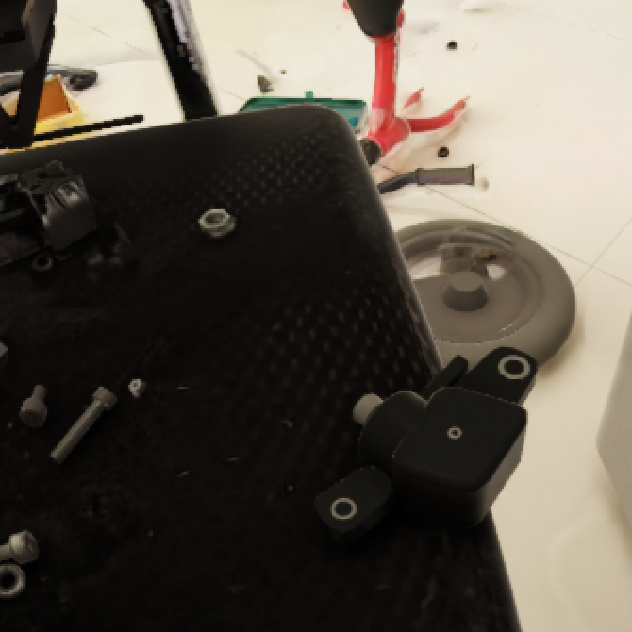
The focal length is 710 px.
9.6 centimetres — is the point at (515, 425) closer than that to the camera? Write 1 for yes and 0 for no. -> 0
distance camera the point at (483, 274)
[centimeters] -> 91.3 centimetres
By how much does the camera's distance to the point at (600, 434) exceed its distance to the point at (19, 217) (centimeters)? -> 33.8 centimetres
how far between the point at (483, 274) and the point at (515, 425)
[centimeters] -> 73.7 centimetres
